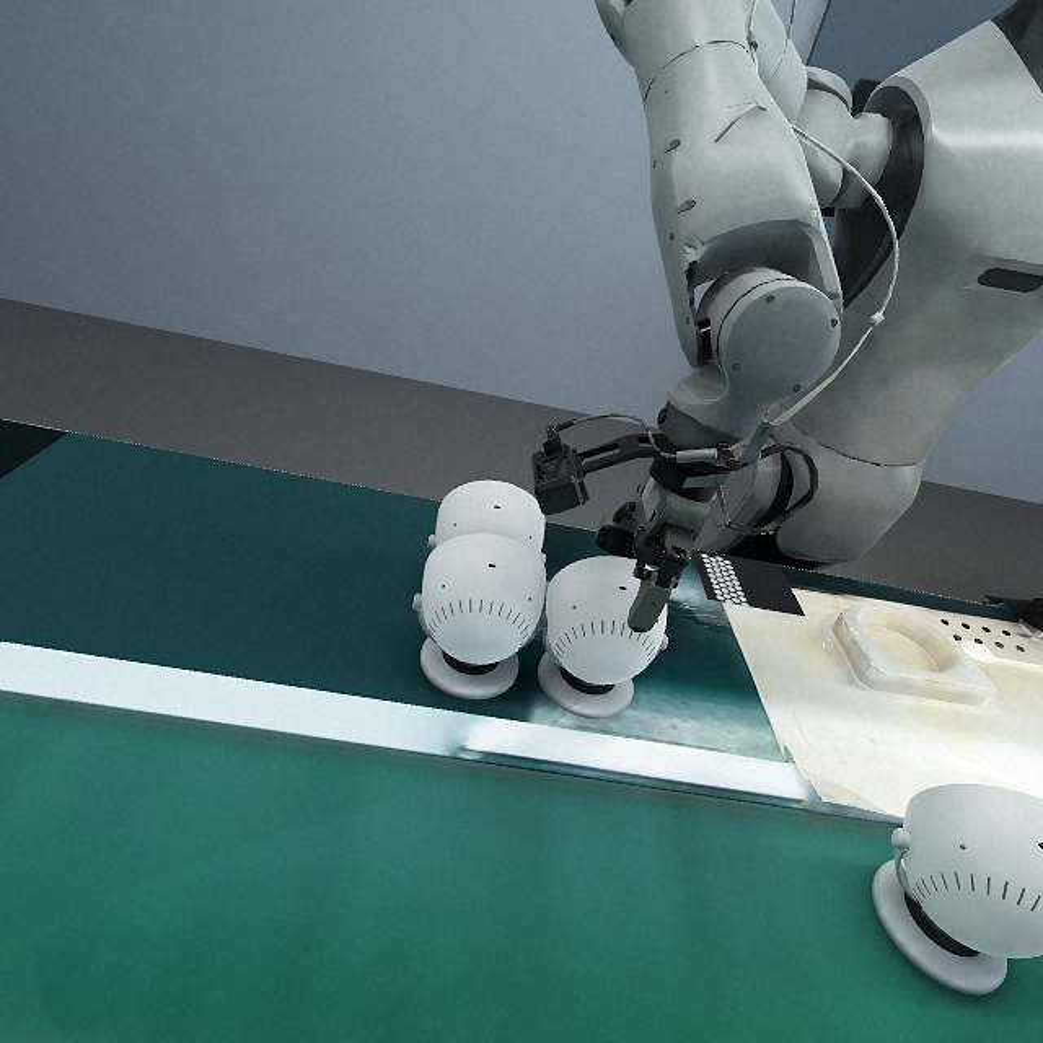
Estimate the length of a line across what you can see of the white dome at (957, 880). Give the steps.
Actual span ≈ 14.8 cm
Edges: (957, 784), (957, 990)
Span in the image = 990 − 784 = 206 px
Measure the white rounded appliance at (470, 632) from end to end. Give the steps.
Actual span ≈ 15.6 cm
Edges: (450, 694), (503, 536)
Span in the image = √((503 − 450)² + (694 − 536)²) = 167 px
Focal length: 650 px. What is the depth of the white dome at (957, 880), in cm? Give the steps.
Depth = focal length × actual span ÷ span in the image = 650 × 14.8 ÷ 206 = 46.7 cm
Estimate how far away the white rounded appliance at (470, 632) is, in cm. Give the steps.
Depth = focal length × actual span ÷ span in the image = 650 × 15.6 ÷ 167 = 60.7 cm
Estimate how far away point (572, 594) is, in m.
0.576
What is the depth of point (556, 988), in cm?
41.6
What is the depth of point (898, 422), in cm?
85.4
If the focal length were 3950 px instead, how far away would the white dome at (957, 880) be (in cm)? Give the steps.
Depth = focal length × actual span ÷ span in the image = 3950 × 14.8 ÷ 206 = 283.8 cm
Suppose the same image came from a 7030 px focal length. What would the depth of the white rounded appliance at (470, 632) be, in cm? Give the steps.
Depth = focal length × actual span ÷ span in the image = 7030 × 15.6 ÷ 167 = 656.7 cm
